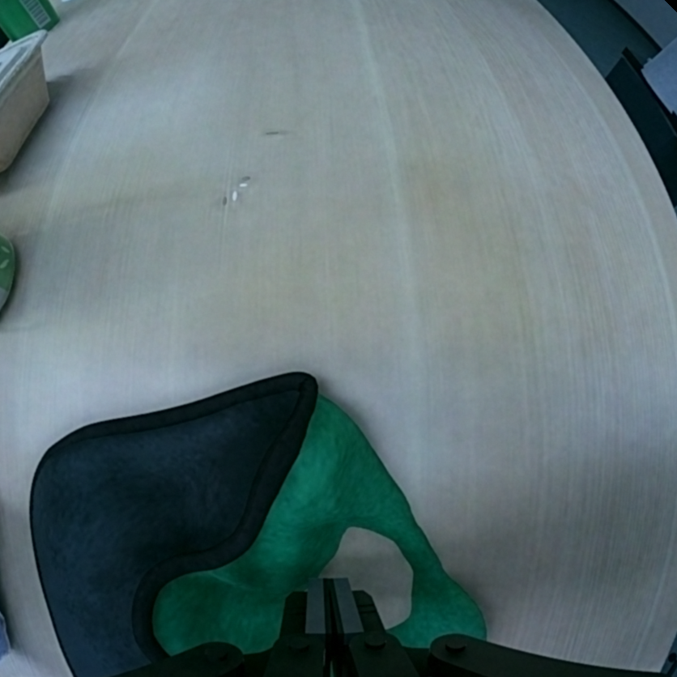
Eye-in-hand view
how far the point at (202, 35) from the point at (268, 558)
[inches] Round it. Just the number.
Answer: 13
how far away is the point at (506, 415) from the camera in this shot
[inches] Round it. Just the number.
Answer: 5
Is the point at (491, 568) located more distant from the camera compared to the point at (614, 310)? True or false?
Answer: false
distance from camera to the point at (469, 617)? [inches] Round it. Just the number.
Answer: 4
